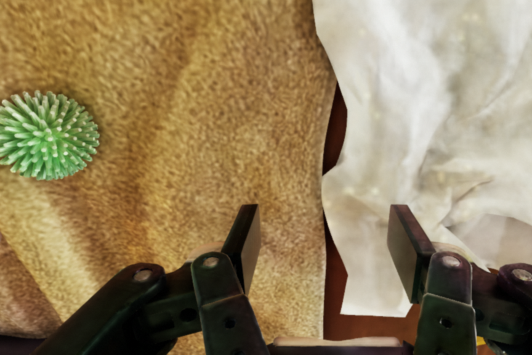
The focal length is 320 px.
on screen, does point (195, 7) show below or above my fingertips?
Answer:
In the 2D image, point (195, 7) is above the fingertips.
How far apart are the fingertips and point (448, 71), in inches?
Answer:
Distance is 3.4 inches.
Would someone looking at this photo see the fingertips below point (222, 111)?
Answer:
Yes.
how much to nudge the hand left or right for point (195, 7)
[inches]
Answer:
That's 2.1 inches to the left.
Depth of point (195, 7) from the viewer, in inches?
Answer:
I'd say 5.1 inches.
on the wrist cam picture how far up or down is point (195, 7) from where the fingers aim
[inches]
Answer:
Go 3.5 inches up.
